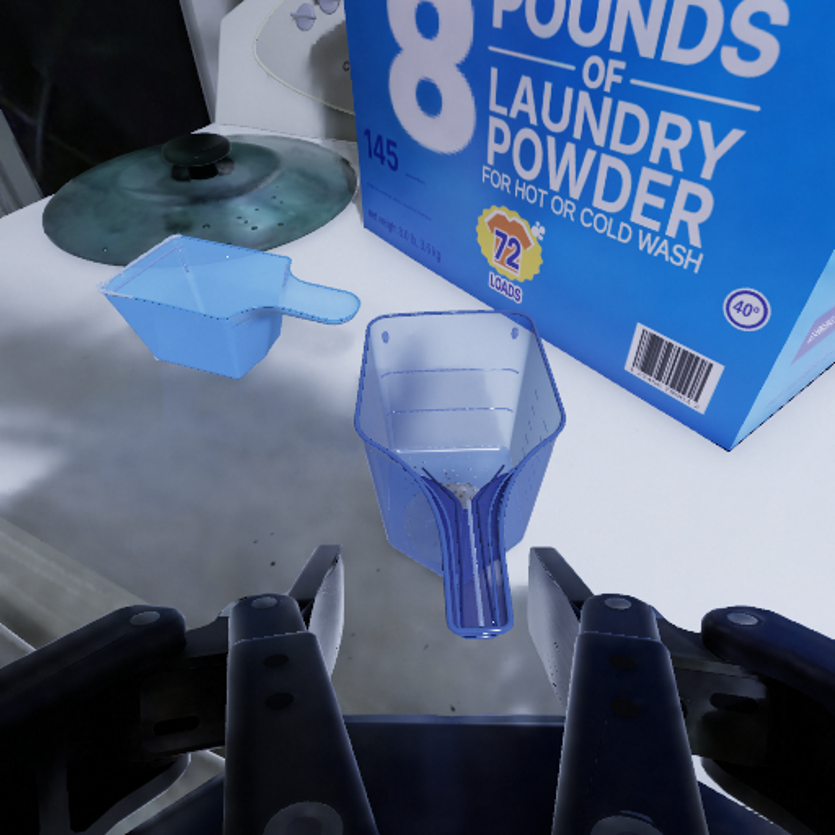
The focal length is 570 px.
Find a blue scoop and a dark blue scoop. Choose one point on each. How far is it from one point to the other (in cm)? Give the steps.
Blue scoop: pixel (243, 287), depth ≈ 31.1 cm
Dark blue scoop: pixel (421, 403), depth ≈ 24.1 cm
Offset in the image plane ≈ 11.7 cm
Depth offset = 31.1 - 24.1 = 7.0 cm
Distance = sqrt(offset in the image plane^2 + depth offset^2) = sqrt(11.7^2 + 7.0^2) = 13.6 cm
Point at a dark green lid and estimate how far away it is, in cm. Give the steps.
Pixel: (105, 216)
Edges: (42, 213), (357, 177)
Size in pixels = sqrt((357 - 42)^2 + (213 - 177)^2) = 317 px
Physical size ≈ 23.9 cm
Depth = focal length * physical size / size in pixels = 570 * 23.9 / 317 = 43.0 cm
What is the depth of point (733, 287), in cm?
21.3
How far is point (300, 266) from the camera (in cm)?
37.4
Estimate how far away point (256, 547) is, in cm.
22.1
